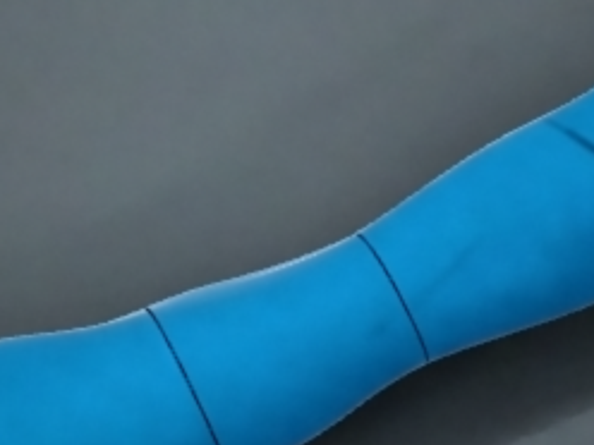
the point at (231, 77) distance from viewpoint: 57 cm.
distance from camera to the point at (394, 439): 55 cm.
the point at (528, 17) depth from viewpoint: 57 cm.
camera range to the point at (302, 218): 56 cm.
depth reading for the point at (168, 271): 56 cm.
